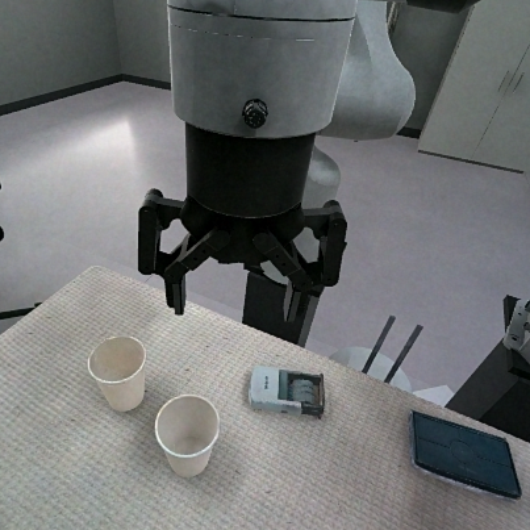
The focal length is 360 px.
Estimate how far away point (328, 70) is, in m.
0.159
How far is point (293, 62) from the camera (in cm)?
14.9
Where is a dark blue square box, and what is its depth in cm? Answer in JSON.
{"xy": [478, 472], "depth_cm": 45.9}
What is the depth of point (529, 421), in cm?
62.0
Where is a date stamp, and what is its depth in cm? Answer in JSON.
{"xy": [297, 388], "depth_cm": 52.7}
